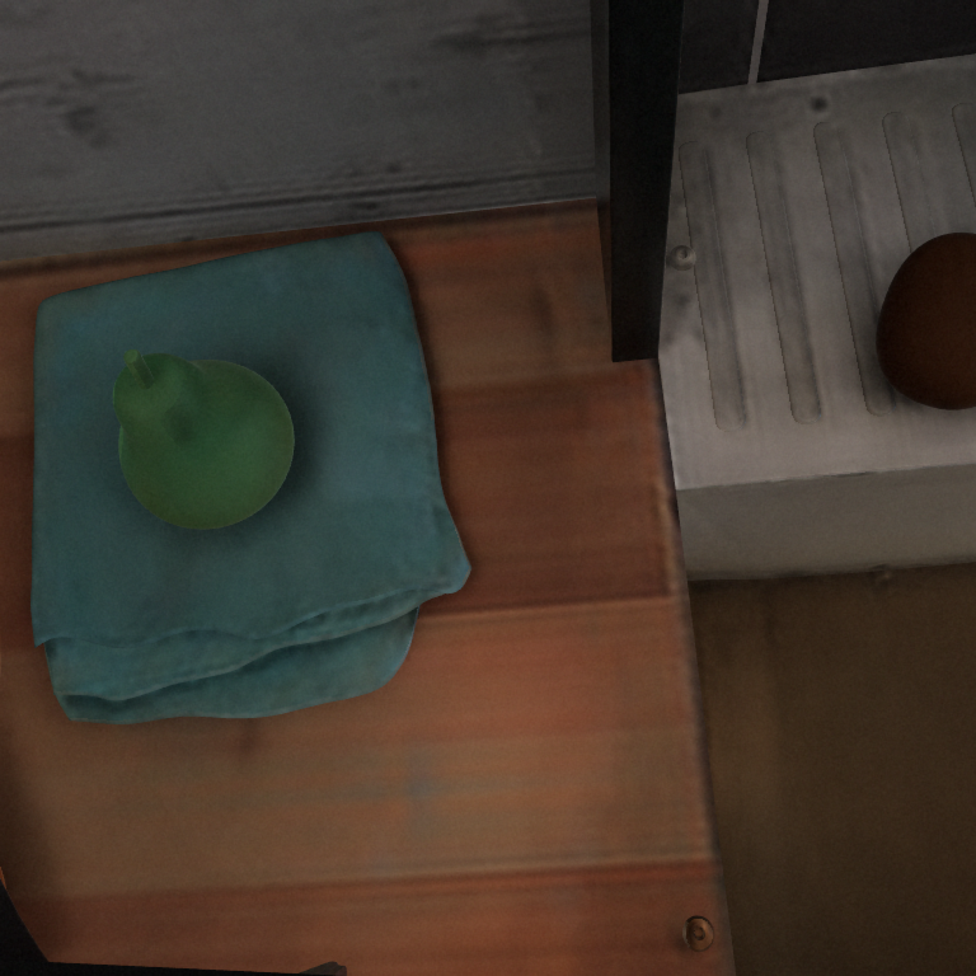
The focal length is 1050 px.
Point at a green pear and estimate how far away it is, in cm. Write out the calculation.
Location: (178, 428)
Edges: (119, 434), (293, 454)
Apparent size = √((293 − 119)² + (454 − 434)²) = 175 px
Actual size ≈ 3.9 cm
Depth = focal length × actual size ÷ apparent size = 1050 × 3.9 ÷ 175 = 23.4 cm
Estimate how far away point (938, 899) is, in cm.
31.4
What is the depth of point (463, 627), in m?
0.252
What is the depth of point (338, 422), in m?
0.264
